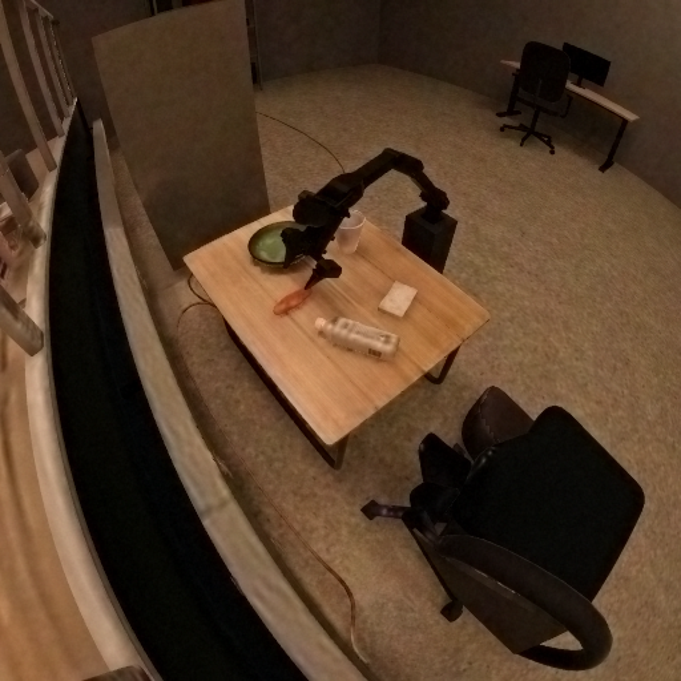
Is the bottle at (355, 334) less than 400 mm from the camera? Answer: Nope
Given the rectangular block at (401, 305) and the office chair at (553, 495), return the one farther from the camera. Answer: Given the rectangular block at (401, 305) and the office chair at (553, 495), the farther one from the lens is the rectangular block.
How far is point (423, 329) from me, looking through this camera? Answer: Point (423, 329) sits 900 mm from the camera.
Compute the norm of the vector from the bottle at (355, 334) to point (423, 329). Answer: The 3D distance between the bottle at (355, 334) and point (423, 329) comes to 202 mm.
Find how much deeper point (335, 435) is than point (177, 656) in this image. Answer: The camera's distance to point (335, 435) is greater than its distance to point (177, 656) by 406 mm.
